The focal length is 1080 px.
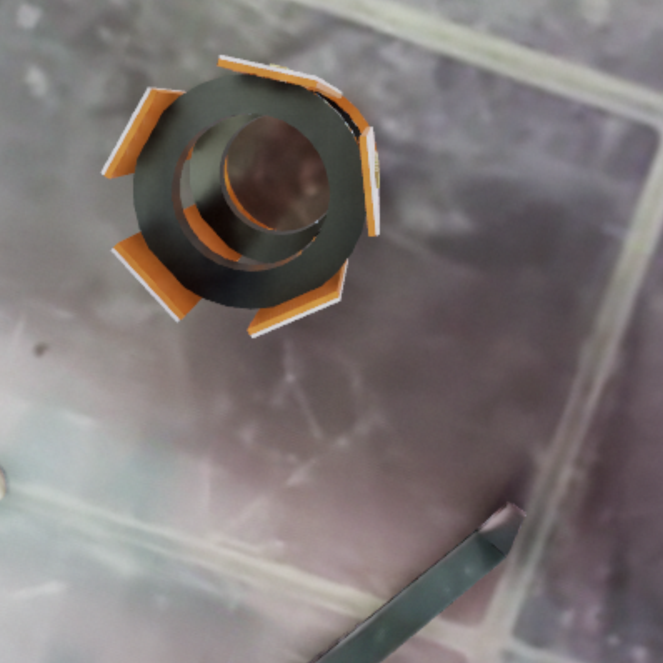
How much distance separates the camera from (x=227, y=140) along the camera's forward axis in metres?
0.211

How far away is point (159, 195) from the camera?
163 mm

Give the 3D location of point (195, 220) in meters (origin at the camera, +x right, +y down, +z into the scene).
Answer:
(-0.026, -0.021, 0.207)

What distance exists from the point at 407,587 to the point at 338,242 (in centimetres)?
13.8

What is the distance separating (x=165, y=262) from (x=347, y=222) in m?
0.028

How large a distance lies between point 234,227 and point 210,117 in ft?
0.179

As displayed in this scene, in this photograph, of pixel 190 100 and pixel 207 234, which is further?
pixel 207 234

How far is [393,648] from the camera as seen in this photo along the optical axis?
0.278 meters

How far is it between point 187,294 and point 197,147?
5.6 centimetres

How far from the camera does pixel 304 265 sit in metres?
0.165

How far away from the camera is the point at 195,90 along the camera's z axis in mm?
160

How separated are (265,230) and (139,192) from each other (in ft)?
0.184

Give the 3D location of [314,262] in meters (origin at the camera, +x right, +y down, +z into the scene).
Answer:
(-0.003, -0.011, 0.164)

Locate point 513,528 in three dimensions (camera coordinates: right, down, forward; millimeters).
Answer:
(44, 47, 261)

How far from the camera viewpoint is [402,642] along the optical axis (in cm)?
27.8

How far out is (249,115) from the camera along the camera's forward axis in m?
0.210

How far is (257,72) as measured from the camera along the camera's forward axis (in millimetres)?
148

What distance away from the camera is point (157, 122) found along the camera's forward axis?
6.34 inches

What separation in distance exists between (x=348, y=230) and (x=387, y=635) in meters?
0.147
